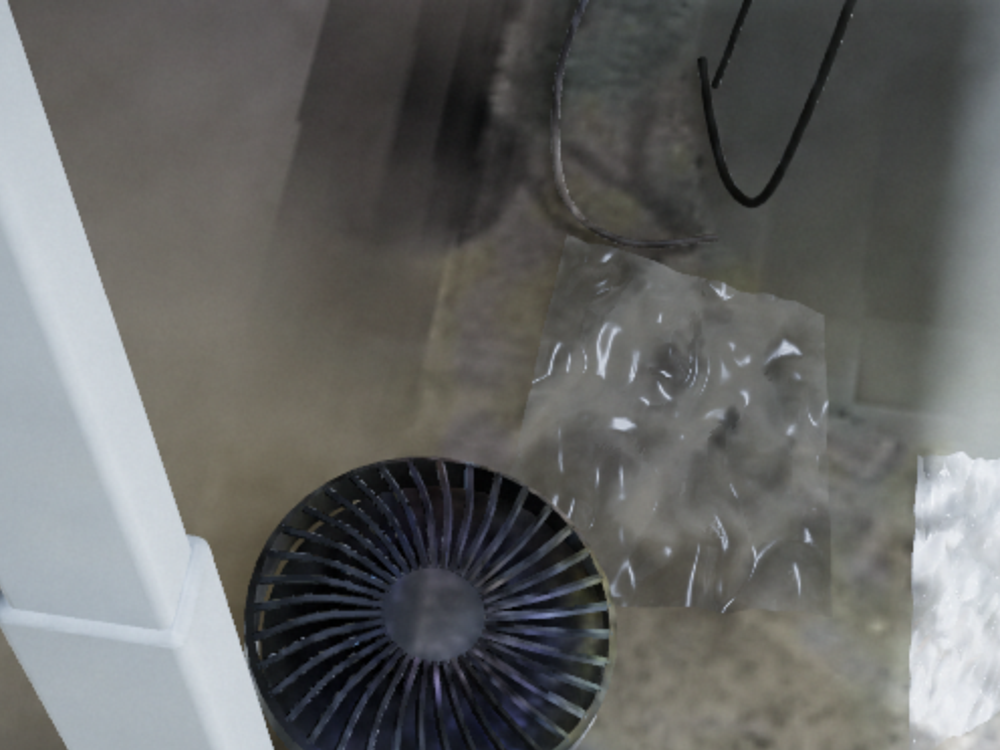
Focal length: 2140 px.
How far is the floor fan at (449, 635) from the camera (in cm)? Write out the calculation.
Physical size ≈ 20.6 cm
Edges: (244, 635), (616, 635)
Size in the image = 616 − 244 = 372 px
Depth = focal length × physical size ÷ size in the image = 2140 × 20.6 ÷ 372 = 118.5 cm
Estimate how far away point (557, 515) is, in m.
1.220
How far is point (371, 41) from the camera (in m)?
1.462
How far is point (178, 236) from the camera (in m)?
1.398
